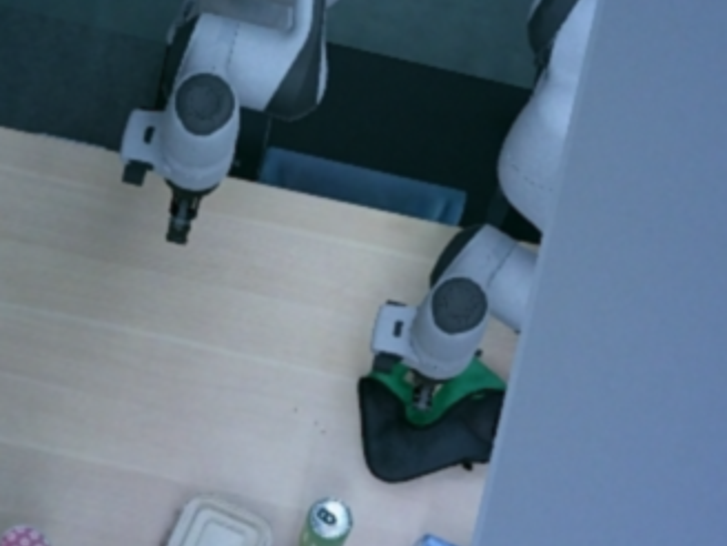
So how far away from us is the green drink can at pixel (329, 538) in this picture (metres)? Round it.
3.7
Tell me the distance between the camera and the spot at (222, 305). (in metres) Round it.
3.9
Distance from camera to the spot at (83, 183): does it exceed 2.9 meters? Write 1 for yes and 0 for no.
1
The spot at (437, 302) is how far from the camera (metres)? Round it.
3.5
